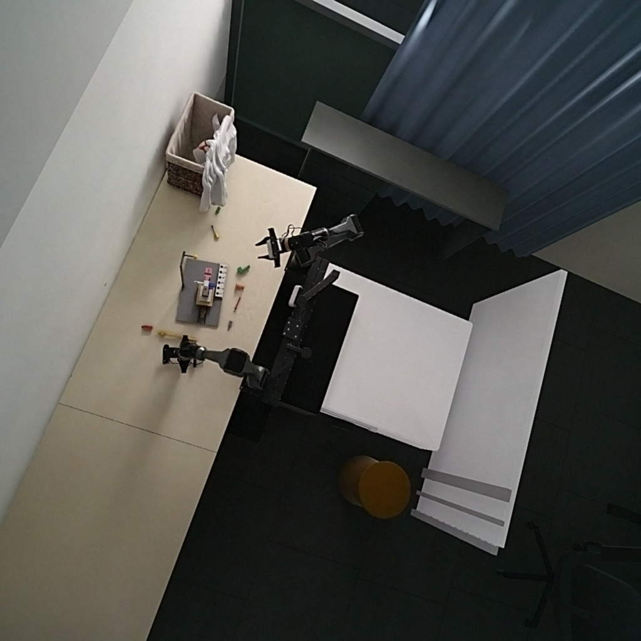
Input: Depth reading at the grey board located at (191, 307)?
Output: 2.33 metres
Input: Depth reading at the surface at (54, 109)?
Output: 1.18 metres
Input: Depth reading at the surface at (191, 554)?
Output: 2.84 metres
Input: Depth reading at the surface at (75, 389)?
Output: 2.17 metres
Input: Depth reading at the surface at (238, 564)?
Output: 2.89 metres
